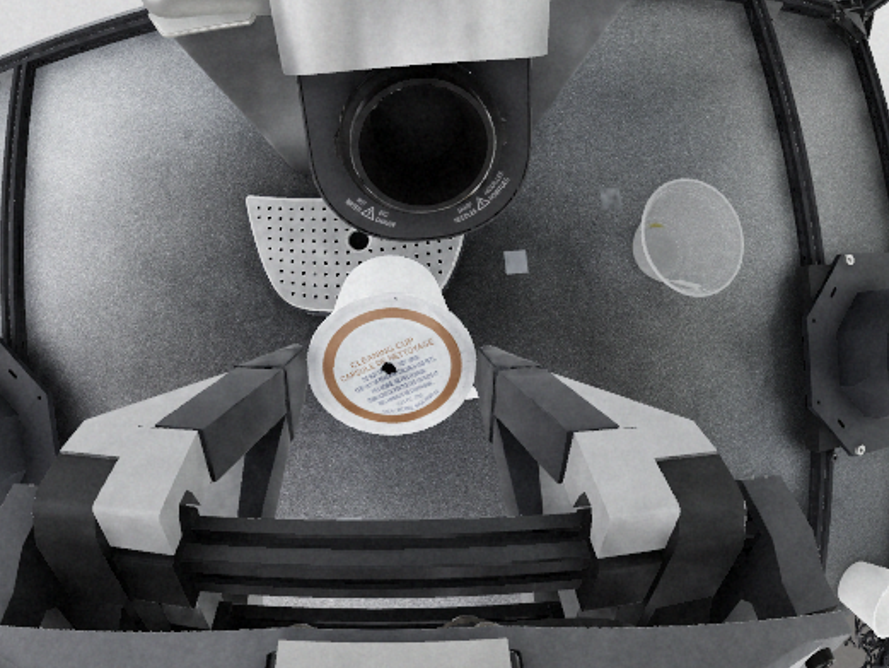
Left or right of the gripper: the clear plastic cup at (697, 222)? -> Right
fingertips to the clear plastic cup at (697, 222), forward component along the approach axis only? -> Roughly 29 cm
